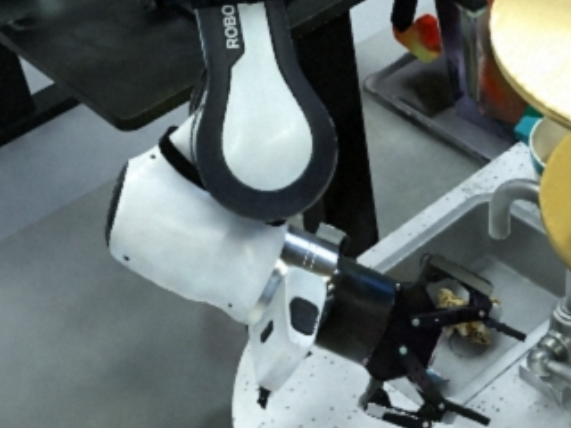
Input: Which of these two is further from the camera: point (502, 150), the tap lever at (552, 364)?
Output: point (502, 150)
Input: Which of these two is further from the camera: point (47, 323), the tap spout at (529, 193)?
Output: point (47, 323)
Input: Which of these two is further from the camera: point (448, 177), point (477, 8)?
Output: point (448, 177)
